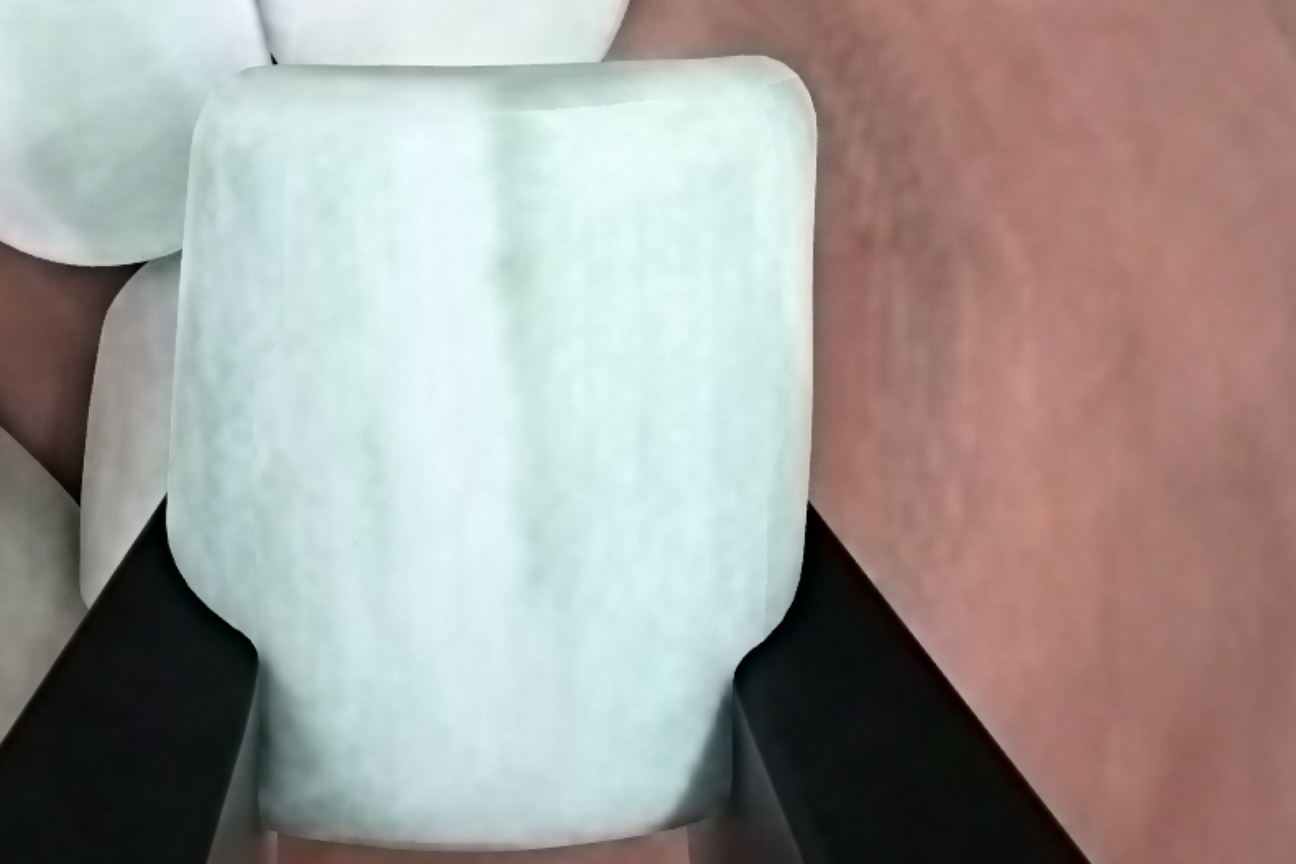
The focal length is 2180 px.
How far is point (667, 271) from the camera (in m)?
0.08
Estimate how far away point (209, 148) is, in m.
0.08
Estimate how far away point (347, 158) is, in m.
0.08
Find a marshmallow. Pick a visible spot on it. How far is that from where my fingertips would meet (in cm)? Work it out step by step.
Where the fingertips would meet: at (474, 549), depth: about 9.8 cm
Marshmallow: at (395, 404), depth: about 7.8 cm
Forward = object depth - fingertip depth = 7.8 - 9.8 = -2.0 cm
Right of the fingertips: about -0.4 cm
Down from the fingertips: about -0.9 cm
Distance = sqrt(forward^2 + right^2 + down^2) = sqrt((-2.0)^2 + (-0.4)^2 + (-0.9)^2) = 2.2 cm
